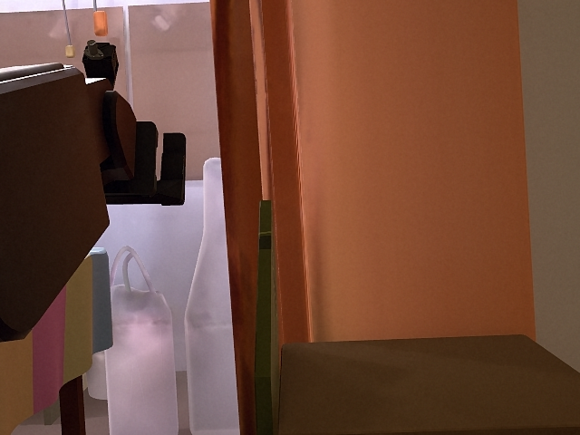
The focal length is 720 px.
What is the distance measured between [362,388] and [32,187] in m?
0.299

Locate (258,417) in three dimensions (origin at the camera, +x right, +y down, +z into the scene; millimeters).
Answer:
(-19, 119, 426)

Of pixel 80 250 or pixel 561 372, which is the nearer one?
pixel 80 250

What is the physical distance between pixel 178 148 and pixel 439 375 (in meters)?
0.301

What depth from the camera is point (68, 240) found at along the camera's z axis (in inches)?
10.94

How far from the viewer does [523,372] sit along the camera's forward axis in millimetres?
499

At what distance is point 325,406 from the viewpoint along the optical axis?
44.4 centimetres

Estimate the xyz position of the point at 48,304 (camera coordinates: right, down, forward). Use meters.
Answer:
(-0.084, 0.030, 0.246)

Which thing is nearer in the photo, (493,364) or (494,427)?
(494,427)

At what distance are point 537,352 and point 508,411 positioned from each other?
0.140m

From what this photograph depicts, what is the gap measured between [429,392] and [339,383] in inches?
2.43

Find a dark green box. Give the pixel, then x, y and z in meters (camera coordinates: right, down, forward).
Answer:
(269, 343), at (-0.013, 0.079, 0.450)

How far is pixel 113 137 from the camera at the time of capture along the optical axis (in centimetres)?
51.8

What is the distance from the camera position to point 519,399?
1.460 ft

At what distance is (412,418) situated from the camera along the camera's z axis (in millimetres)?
418

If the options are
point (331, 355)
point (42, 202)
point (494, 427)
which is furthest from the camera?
point (331, 355)

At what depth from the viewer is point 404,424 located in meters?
0.408

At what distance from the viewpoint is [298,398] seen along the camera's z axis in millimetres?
462
